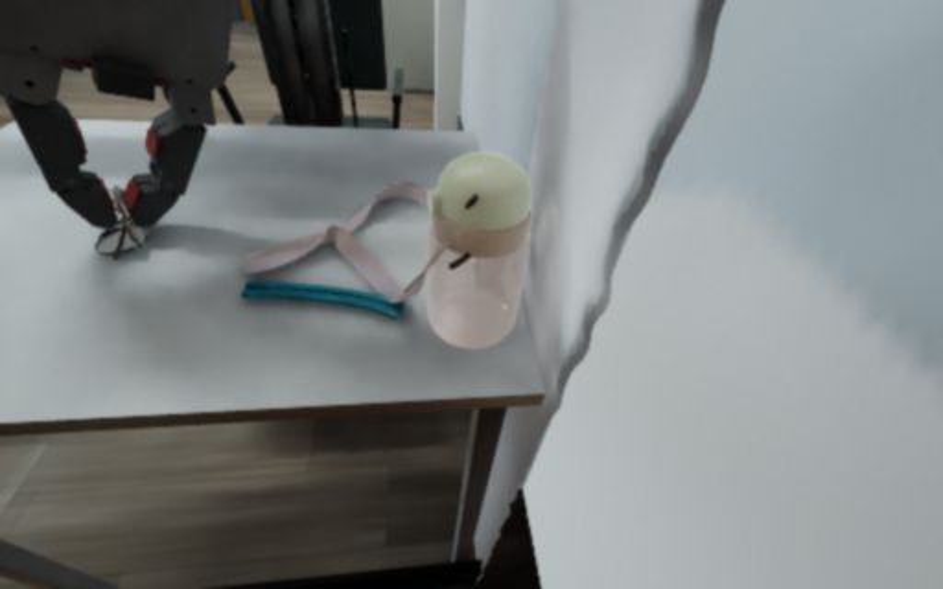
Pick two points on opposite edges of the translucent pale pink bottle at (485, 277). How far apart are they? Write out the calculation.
Actual size ≈ 8.7 cm
Opposite edges: (427, 277), (524, 277)
Size in the image = 524 - 427 = 97 px
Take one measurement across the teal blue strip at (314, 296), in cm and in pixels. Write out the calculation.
Actual size ≈ 17.3 cm
Opposite edges: (245, 286), (404, 309)
Size in the image = √((404 - 245)² + (309 - 286)²) = 161 px
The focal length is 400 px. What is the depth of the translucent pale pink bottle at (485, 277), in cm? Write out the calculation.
Depth = focal length × actual size / size in the image = 400 × 8.7 / 97 = 35.9 cm
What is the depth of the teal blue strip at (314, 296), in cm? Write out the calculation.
Depth = focal length × actual size / size in the image = 400 × 17.3 / 161 = 43.0 cm
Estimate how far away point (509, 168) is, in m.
0.307
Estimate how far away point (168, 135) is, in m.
0.435
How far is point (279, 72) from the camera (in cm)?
90.9
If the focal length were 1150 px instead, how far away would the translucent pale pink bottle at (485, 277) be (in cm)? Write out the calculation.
Depth = focal length × actual size / size in the image = 1150 × 8.7 / 97 = 103.1 cm
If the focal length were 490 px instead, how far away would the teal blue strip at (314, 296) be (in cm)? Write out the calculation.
Depth = focal length × actual size / size in the image = 490 × 17.3 / 161 = 52.7 cm
